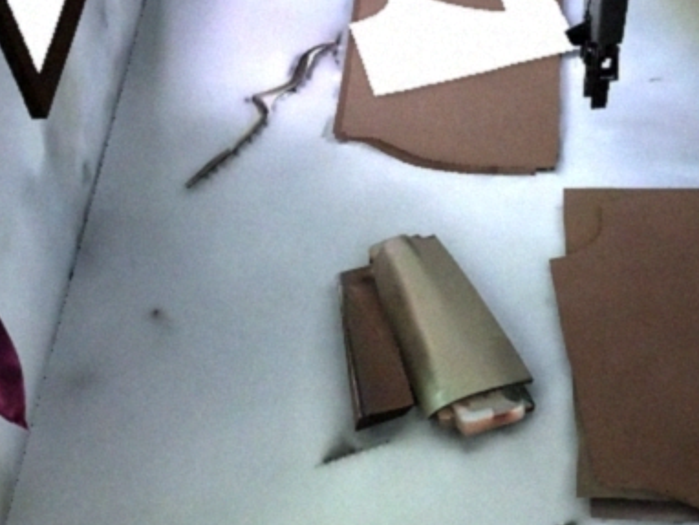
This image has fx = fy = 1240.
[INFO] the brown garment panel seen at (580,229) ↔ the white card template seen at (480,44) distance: 46 centimetres
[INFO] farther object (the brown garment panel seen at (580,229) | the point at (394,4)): the point at (394,4)
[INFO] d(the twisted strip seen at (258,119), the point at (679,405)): 89 centimetres
